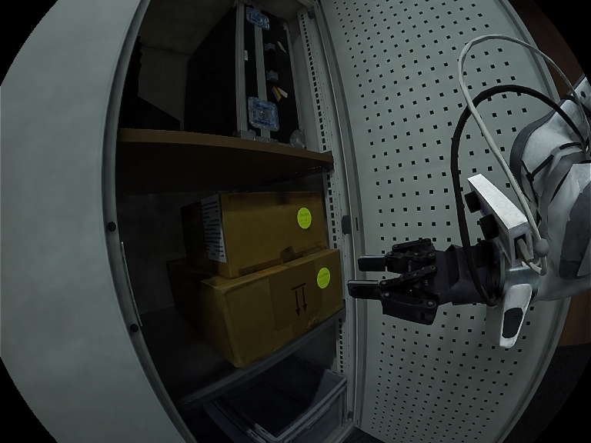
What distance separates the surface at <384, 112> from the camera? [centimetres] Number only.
52.3
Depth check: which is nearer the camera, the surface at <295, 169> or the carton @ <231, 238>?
carton @ <231, 238>
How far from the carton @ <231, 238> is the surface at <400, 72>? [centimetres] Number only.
60.1
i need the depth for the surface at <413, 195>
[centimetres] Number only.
49.7
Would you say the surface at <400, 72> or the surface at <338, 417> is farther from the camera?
surface at <338, 417>
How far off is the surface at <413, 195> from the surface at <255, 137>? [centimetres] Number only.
44.1
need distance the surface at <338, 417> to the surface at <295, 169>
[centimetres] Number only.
104.9
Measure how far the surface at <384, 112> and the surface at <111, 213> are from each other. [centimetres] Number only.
63.7
